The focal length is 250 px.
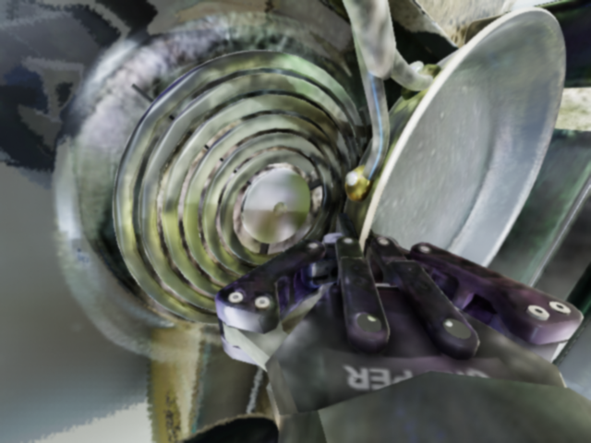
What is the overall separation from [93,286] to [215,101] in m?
0.111

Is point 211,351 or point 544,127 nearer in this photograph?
point 211,351

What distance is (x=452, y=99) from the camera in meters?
0.198

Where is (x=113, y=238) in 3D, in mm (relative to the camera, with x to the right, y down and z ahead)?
(-91, 9, 123)

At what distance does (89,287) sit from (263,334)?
0.333 feet

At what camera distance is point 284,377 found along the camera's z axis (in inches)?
2.54

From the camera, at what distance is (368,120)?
0.169 m

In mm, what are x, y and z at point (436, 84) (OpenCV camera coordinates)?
(68, -66, 118)

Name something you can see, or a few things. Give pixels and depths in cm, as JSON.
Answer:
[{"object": "frying pan", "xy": [439, 190], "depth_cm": 24.4}]

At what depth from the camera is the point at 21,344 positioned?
0.117 meters

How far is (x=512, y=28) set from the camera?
149 millimetres

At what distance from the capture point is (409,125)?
11.9cm

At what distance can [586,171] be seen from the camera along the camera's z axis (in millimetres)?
326

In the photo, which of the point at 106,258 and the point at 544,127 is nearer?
the point at 106,258

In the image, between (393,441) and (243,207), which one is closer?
(393,441)

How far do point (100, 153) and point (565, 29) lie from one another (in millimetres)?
386

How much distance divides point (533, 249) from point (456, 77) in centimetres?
32.6

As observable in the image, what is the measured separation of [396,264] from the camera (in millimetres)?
100
